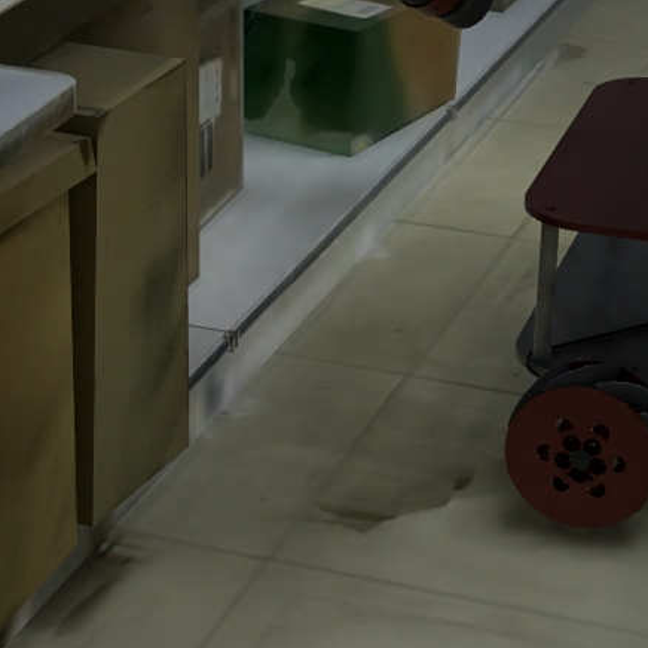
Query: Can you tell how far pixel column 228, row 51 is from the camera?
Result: About 10.2 ft.
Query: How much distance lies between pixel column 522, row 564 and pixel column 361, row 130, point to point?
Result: About 3.2 ft.
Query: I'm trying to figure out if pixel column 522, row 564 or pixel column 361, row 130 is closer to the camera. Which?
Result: Pixel column 522, row 564.
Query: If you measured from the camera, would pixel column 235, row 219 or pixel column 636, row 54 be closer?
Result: Pixel column 235, row 219.
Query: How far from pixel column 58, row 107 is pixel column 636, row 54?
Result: About 9.0 ft.
